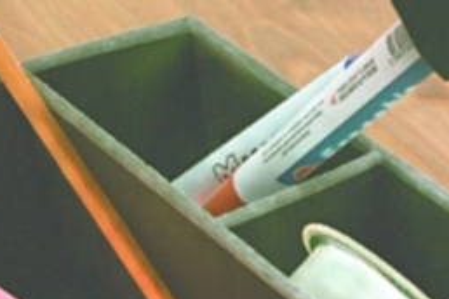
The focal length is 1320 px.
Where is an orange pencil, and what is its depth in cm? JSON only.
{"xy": [86, 188], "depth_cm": 40.0}
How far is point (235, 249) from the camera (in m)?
0.35
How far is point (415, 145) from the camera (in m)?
0.50
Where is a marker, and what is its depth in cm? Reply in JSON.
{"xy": [317, 126], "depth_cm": 37.6}
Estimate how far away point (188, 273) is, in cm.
39.2
